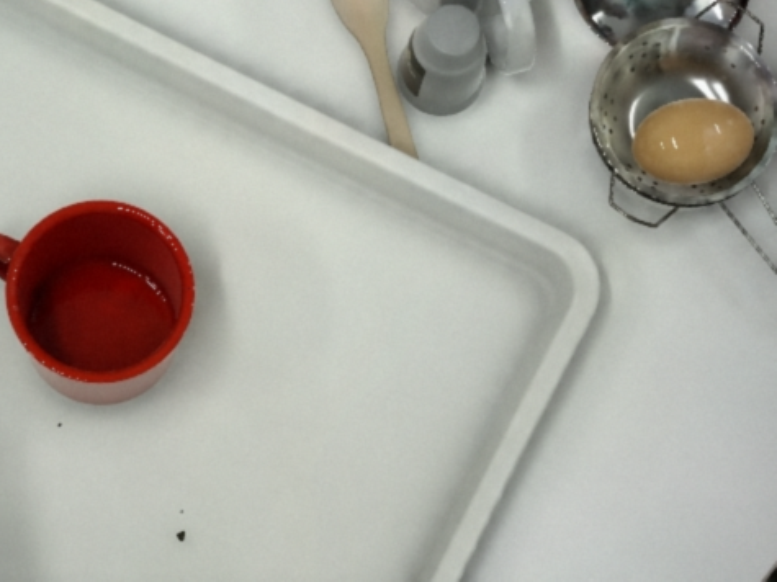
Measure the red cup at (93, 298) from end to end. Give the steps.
Physical span ≈ 9.2 cm
Endpoints: (18, 337), (186, 251)
Apparent span = √((186 − 18)² + (337 − 251)²) = 189 px
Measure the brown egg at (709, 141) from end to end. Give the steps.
Physical span ≈ 6.2 cm
Endpoints: (633, 141), (753, 141)
Apparent span = 753 − 633 = 120 px
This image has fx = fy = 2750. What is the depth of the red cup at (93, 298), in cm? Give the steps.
Distance = focal length × physical span ÷ apparent span = 2750 × 9.2 ÷ 189 = 133.9 cm
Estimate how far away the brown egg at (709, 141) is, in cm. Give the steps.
Distance = focal length × physical span ÷ apparent span = 2750 × 6.2 ÷ 120 = 142.1 cm
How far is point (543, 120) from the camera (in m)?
1.455
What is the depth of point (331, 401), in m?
1.405
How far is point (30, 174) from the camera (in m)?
1.430
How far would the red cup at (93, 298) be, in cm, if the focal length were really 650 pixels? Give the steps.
Distance = focal length × physical span ÷ apparent span = 650 × 9.2 ÷ 189 = 31.6 cm
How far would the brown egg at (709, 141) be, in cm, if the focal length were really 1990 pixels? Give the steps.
Distance = focal length × physical span ÷ apparent span = 1990 × 6.2 ÷ 120 = 102.8 cm
